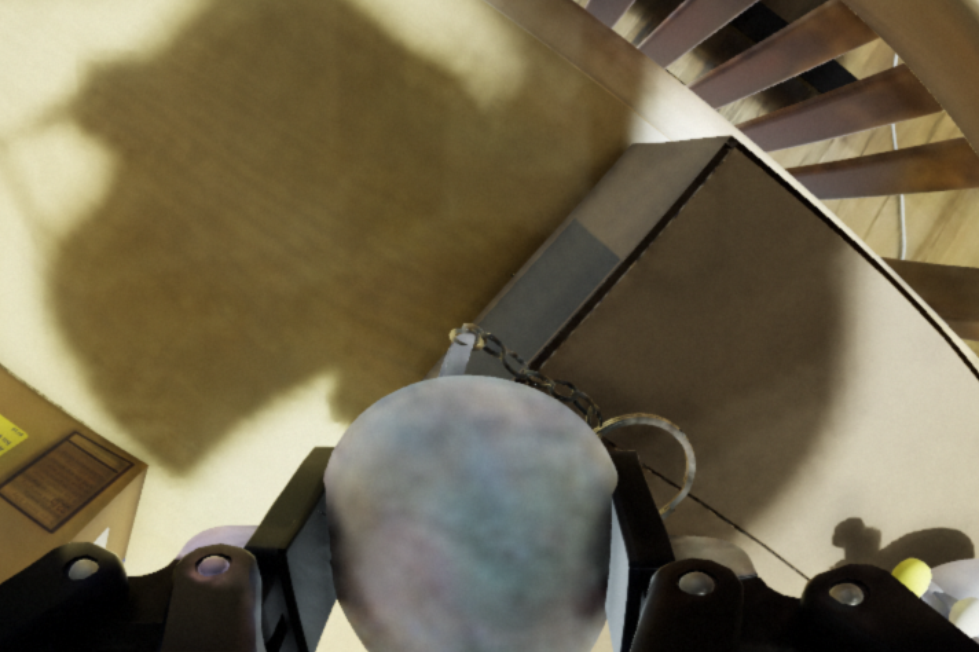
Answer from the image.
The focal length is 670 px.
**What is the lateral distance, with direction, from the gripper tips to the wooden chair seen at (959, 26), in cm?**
About 16.7 cm to the right, I think.

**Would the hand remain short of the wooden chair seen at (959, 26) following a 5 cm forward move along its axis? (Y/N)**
Y

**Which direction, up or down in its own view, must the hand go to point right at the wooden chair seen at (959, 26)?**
Head up to aim at the wooden chair seen at (959, 26).

